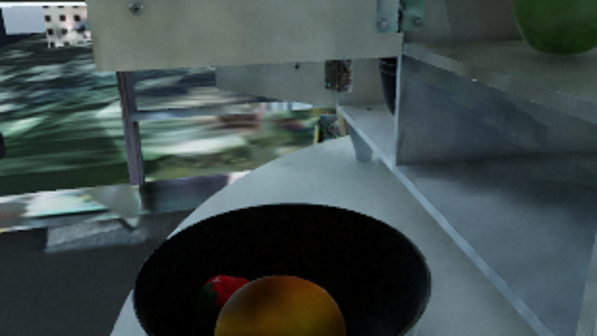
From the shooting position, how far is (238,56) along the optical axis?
0.36 meters

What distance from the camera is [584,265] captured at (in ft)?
0.90

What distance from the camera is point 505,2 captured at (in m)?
0.39

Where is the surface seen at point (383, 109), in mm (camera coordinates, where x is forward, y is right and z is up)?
(637, 119, 82)

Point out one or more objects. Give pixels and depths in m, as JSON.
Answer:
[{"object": "green apple", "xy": [551, 8], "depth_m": 0.277}]

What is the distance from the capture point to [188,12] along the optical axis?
0.34 m

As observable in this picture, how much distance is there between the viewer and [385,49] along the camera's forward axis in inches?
14.99

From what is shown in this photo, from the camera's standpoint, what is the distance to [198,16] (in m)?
0.35

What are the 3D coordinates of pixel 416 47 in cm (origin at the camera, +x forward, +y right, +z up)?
(36.5, 9.5, 9.6)

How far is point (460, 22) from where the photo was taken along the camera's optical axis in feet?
1.28

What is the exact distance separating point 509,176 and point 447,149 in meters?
0.06

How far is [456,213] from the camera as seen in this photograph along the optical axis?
1.113 feet
